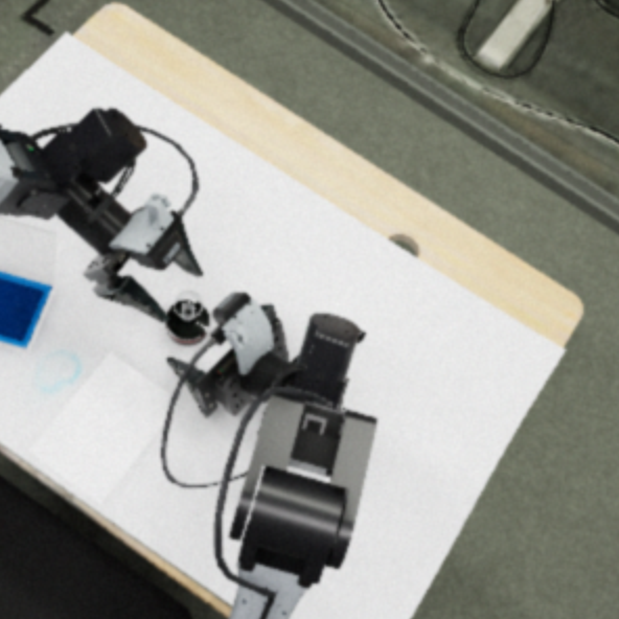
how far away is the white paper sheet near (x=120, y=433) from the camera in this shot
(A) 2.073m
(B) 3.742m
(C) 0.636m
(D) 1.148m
D
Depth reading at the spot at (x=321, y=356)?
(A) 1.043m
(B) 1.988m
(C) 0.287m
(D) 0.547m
A
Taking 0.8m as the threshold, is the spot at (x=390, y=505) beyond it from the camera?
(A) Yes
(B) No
A
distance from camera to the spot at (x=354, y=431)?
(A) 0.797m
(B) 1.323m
A
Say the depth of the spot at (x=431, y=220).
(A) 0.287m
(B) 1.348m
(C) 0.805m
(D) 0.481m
B
